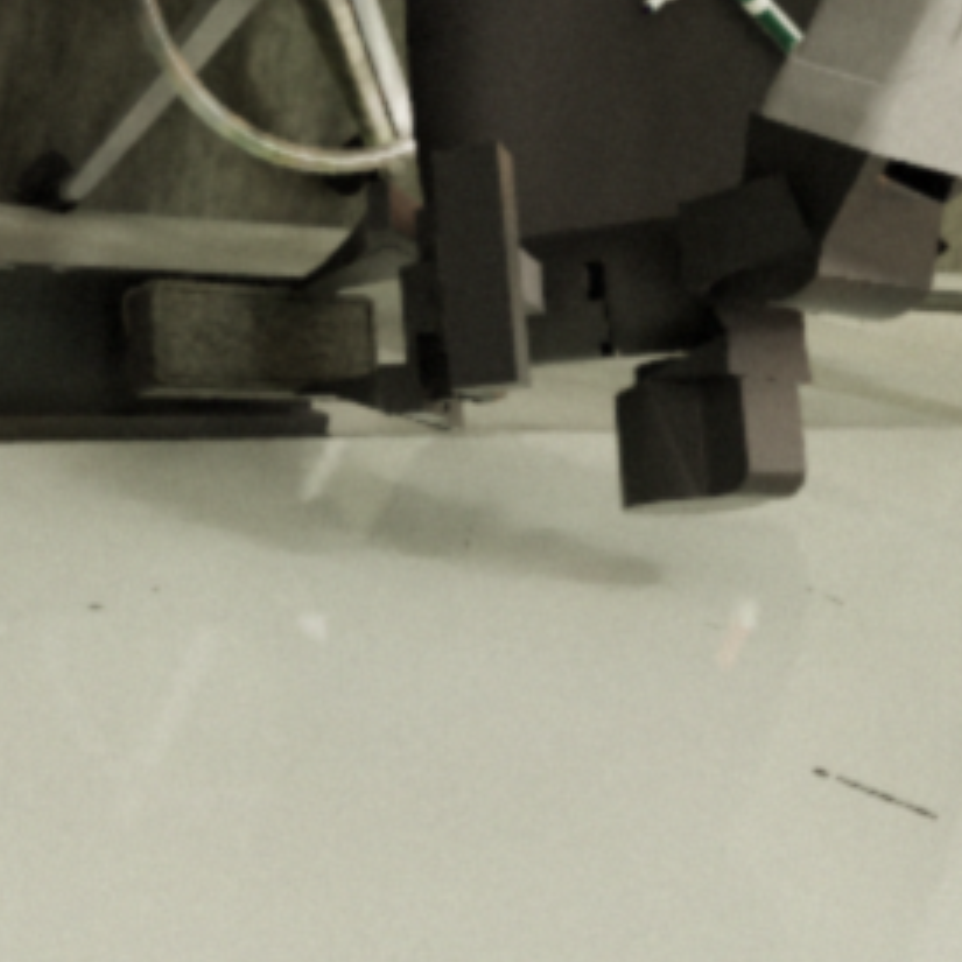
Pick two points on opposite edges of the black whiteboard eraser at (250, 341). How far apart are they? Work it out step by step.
Actual size ≈ 5.1 cm
Edges: (250, 287), (250, 398)
Size in the image = 398 - 287 = 111 px
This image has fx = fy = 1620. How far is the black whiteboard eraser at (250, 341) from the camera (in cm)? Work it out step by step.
Depth = focal length * actual size / size in the image = 1620 * 5.1 / 111 = 74.4 cm
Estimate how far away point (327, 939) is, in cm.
35.3
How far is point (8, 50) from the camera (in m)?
1.651
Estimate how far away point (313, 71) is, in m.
1.852
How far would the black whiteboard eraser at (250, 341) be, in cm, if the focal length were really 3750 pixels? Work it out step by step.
Depth = focal length * actual size / size in the image = 3750 * 5.1 / 111 = 172.3 cm
